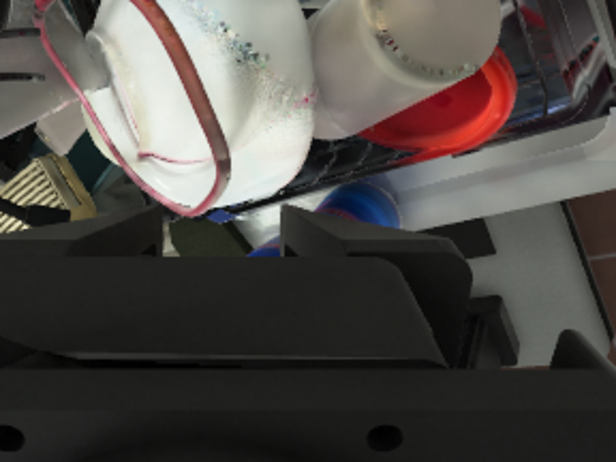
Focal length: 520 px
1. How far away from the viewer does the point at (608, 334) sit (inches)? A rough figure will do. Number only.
50
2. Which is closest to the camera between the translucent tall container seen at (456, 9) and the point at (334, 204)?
translucent tall container seen at (456, 9)
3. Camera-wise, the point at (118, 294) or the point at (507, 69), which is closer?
point at (118, 294)
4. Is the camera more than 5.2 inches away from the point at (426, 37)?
yes
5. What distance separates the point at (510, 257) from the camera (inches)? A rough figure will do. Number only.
47
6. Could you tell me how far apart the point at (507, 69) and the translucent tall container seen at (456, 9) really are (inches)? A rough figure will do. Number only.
2
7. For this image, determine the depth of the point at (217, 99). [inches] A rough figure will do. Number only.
9
